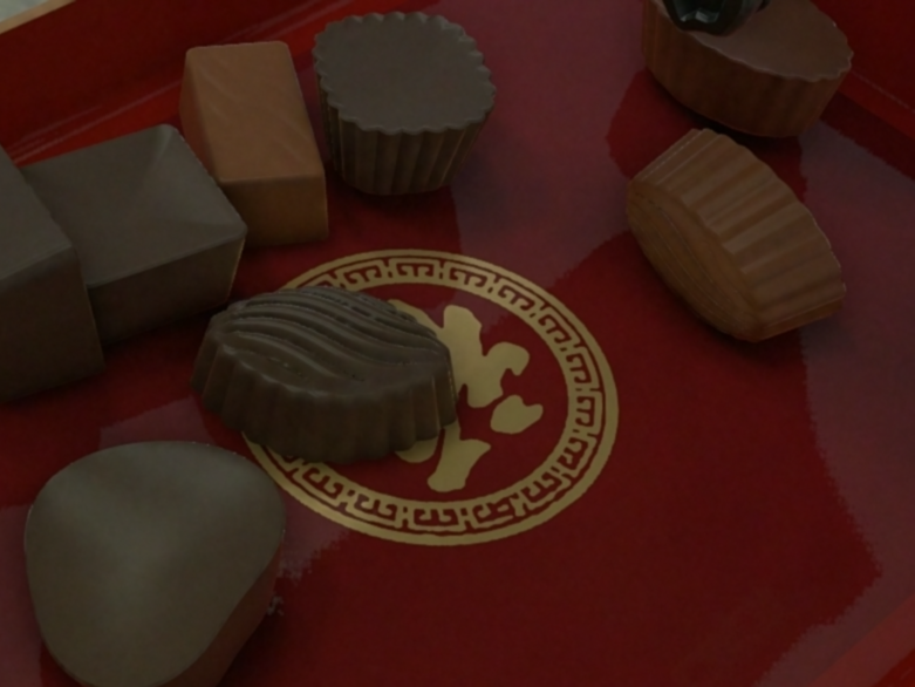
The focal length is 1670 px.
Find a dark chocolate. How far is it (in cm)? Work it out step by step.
Pixel: (299, 373)
Edges: (192, 375), (454, 375)
Size in the image = 454 − 192 = 262 px
Real size ≈ 3.7 cm
Depth = focal length × real size / size in the image = 1670 × 3.7 / 262 = 23.6 cm
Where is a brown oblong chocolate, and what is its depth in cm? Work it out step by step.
Pixel: (779, 262)
Edges: (662, 153), (800, 325)
Size in the image = √((800 − 662)² + (325 − 153)²) = 221 px
Real size ≈ 3.4 cm
Depth = focal length × real size / size in the image = 1670 × 3.4 / 221 = 25.7 cm
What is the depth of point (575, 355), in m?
0.247
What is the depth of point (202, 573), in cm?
19.8
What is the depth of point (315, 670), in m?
0.209
